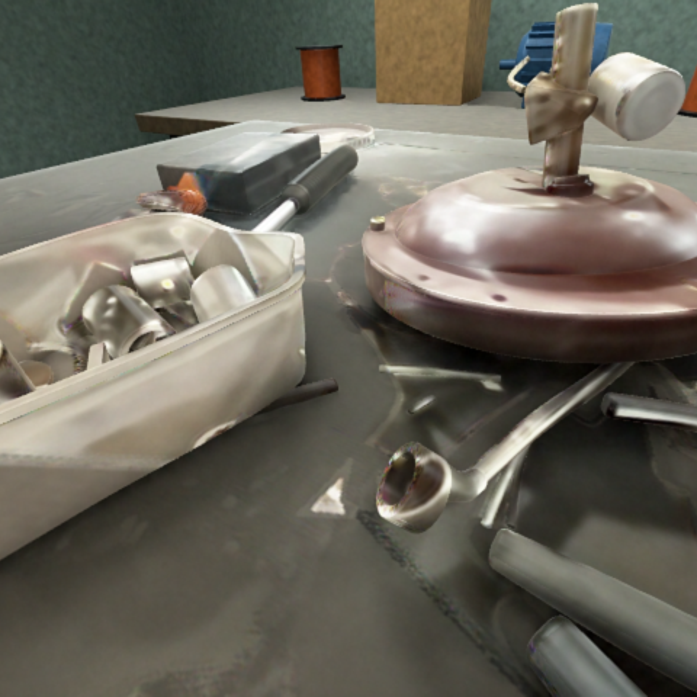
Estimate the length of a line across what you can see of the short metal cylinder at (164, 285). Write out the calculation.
Physical span: about 2.3 cm
Edge pixels: (159, 261), (168, 304)
Span in the image = sqrt((168 - 159)^2 + (304 - 261)^2) = 44 px
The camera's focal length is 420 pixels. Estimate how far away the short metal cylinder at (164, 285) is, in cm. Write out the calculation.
Distance = focal length * physical span / span in the image = 420 * 2.3 / 44 = 22.0 cm
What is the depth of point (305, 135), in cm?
45.6
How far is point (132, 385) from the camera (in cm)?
12.9
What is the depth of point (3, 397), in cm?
13.0
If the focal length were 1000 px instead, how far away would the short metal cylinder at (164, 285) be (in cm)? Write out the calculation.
Distance = focal length * physical span / span in the image = 1000 * 2.3 / 44 = 52.3 cm
